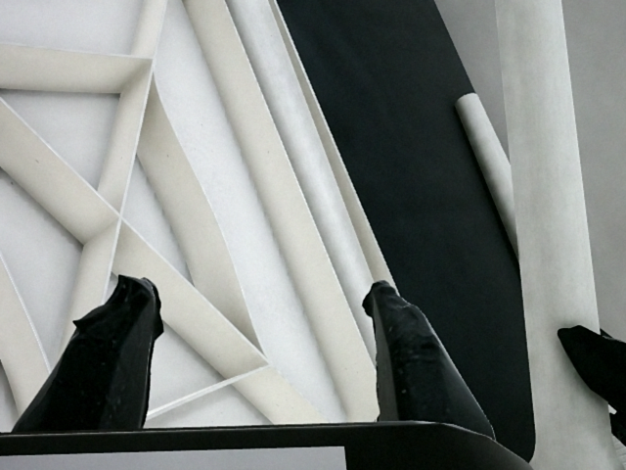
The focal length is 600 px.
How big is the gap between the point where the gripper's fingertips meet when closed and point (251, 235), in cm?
24.9

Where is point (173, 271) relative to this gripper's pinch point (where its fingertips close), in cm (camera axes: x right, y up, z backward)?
(-5.7, -0.5, -15.0)

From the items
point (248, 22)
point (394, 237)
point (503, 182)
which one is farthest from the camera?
point (503, 182)

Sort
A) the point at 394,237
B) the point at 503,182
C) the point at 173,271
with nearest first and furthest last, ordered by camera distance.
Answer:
1. the point at 173,271
2. the point at 394,237
3. the point at 503,182

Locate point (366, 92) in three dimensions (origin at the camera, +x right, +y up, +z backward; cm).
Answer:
(5.1, 13.6, -57.1)

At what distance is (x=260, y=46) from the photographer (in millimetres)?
406

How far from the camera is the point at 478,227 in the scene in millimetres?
630

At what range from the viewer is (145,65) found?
33.4 cm

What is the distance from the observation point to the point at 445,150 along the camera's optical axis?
64.6 cm

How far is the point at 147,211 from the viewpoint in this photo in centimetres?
33.3

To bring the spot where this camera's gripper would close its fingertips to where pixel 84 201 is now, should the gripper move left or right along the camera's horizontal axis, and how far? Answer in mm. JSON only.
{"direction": "left", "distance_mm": 96}

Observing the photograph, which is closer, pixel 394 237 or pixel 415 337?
pixel 415 337

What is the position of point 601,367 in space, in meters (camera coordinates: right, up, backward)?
(0.149, -0.068, -0.308)

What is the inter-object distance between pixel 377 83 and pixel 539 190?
0.313 meters

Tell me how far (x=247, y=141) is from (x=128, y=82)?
3.48 inches

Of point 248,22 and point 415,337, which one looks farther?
point 248,22

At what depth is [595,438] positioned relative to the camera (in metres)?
0.326

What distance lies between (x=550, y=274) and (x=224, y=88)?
0.790ft

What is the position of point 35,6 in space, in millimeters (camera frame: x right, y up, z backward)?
(-155, 128, -334)

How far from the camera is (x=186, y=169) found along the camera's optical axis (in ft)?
1.061

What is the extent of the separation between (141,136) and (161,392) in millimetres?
142

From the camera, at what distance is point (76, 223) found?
0.952 feet

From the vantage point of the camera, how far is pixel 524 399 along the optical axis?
55.8cm

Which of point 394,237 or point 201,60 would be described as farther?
point 394,237

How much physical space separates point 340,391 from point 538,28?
9.38 inches

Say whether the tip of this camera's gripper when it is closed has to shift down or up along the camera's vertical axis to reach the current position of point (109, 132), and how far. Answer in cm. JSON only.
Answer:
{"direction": "up", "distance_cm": 7.0}

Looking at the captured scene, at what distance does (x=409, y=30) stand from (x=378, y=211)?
0.301 m
